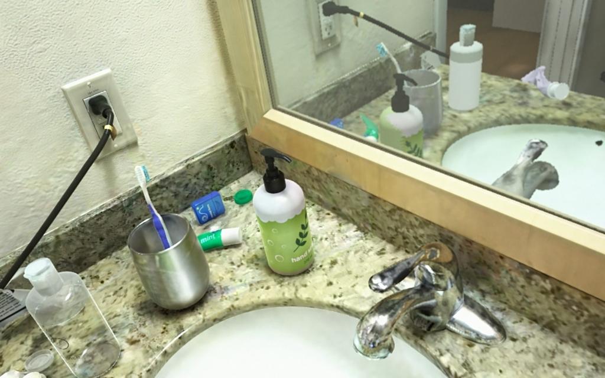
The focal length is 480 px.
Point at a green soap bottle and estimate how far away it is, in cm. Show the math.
Position in the image: (280, 221)
Edge pixels: (260, 233), (308, 222)
Size in pixels = sqrt((308 - 260)**2 + (233 - 222)**2) = 49 px
Real size ~ 6.5 cm
Depth = focal length * real size / size in pixels = 480 * 6.5 / 49 = 63.7 cm
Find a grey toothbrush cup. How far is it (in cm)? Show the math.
Position in the image: (166, 286)
Edge pixels: (138, 274), (202, 248)
Size in pixels = sqrt((202 - 138)**2 + (274 - 248)**2) = 69 px
Real size ~ 8.3 cm
Depth = focal length * real size / size in pixels = 480 * 8.3 / 69 = 57.7 cm
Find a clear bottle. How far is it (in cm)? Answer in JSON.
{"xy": [63, 323], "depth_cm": 50.6}
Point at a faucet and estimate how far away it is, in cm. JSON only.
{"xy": [439, 258], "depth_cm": 49.9}
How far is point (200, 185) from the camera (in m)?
0.82
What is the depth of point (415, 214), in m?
0.60
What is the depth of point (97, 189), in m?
0.72
